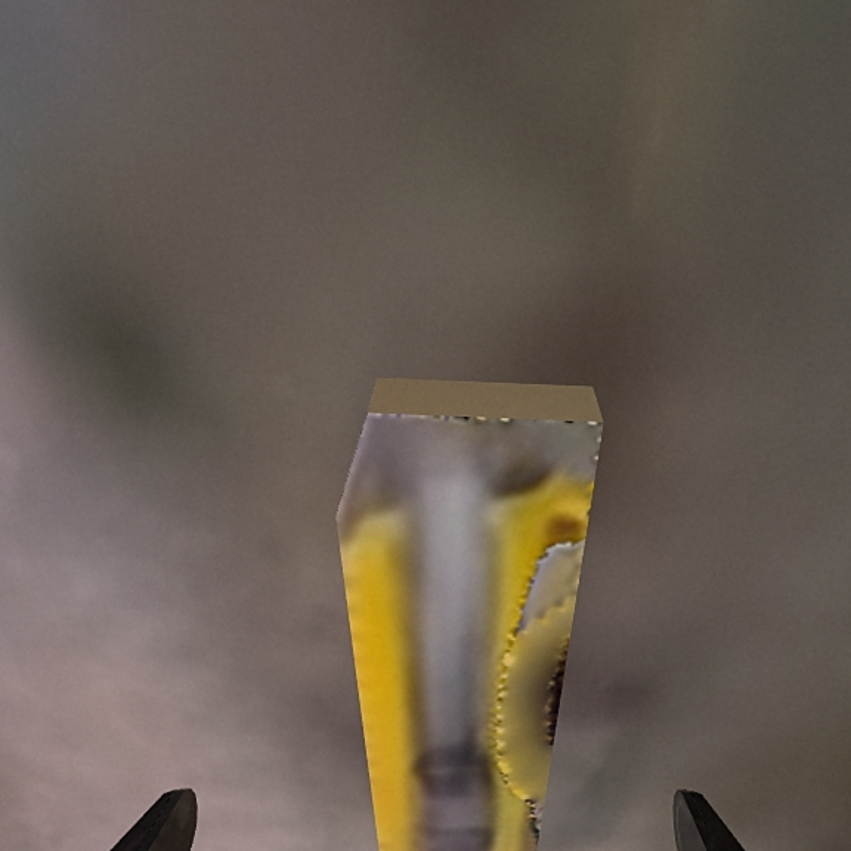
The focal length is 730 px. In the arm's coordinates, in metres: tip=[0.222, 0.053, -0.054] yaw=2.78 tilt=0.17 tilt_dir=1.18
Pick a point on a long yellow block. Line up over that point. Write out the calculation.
Long yellow block: pixel (492, 644)
Going straight down, the gripper lands at: (444, 620)
Error right in the picture ≈ 0.008 m
Error up in the picture ≈ -0.005 m
Picture right, in the arm's axes = (cos(yaw), sin(yaw)) = (cos(2.78), sin(2.78)) = (-0.935, 0.354)
Picture up, in the arm's axes = (-sin(yaw), cos(yaw)) = (-0.354, -0.935)
Move = error right × picture right + error up × picture up = 0.008 × (-0.935, 0.354) + (-0.005) × (-0.354, -0.935) = (-0.006, 0.008) m
New position = tip + move = (0.222, 0.053) + (-0.006, 0.008) = (0.216, 0.061) m
Length of the move = √((-0.006)² + 0.008²) = 0.010 m
Lined up before the move (within 0.02 m)? 0.010 < 0.02, so yes
